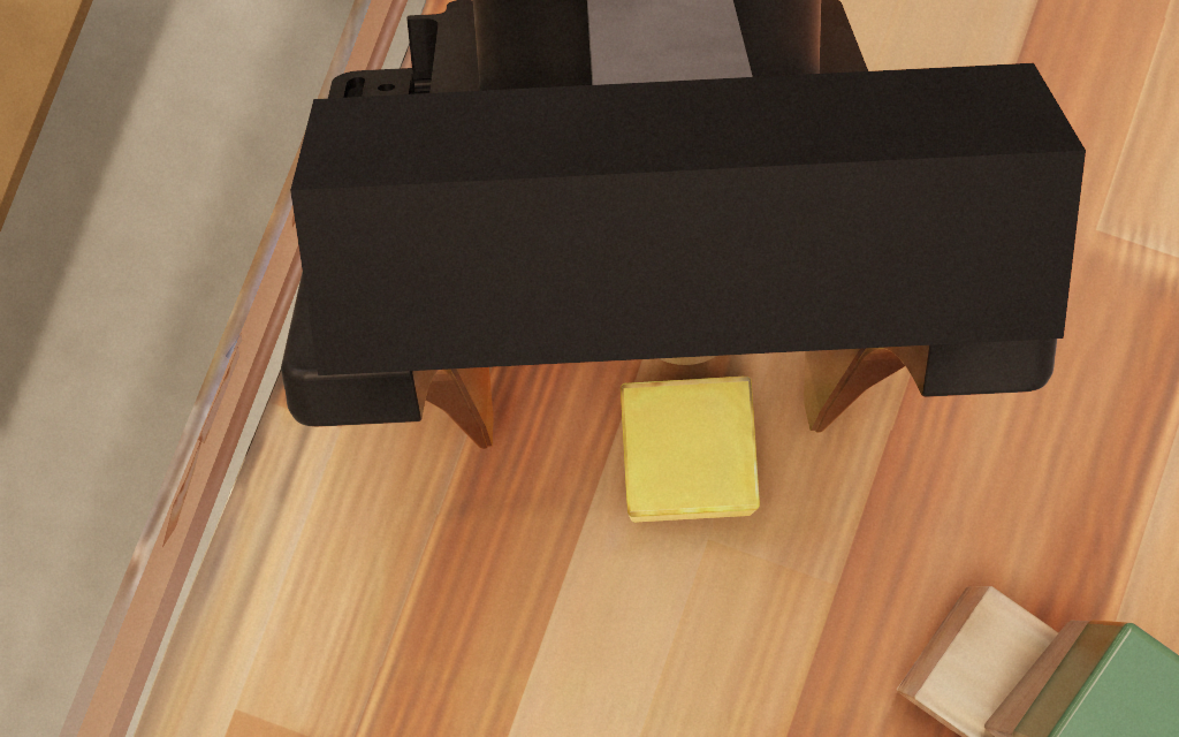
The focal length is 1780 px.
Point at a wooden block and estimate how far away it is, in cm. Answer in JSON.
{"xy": [971, 644], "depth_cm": 37.5}
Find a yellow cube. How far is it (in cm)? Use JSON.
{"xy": [707, 478], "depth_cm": 38.2}
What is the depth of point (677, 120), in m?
0.212
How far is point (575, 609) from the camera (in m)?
0.409
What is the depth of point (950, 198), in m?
0.204
